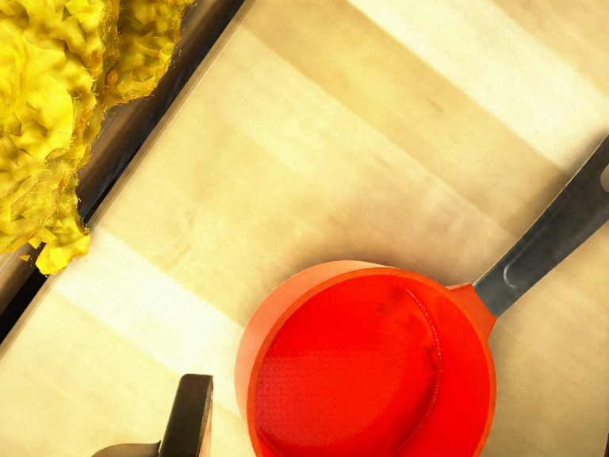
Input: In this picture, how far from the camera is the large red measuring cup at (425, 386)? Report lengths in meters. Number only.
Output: 0.234
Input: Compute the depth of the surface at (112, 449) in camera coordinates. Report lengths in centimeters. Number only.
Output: 12.1
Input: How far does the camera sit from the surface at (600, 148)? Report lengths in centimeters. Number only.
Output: 22.0
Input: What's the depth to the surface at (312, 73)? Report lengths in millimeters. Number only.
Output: 221
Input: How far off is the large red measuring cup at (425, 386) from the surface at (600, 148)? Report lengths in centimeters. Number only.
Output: 9.4
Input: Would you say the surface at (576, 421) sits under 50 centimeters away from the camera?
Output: yes
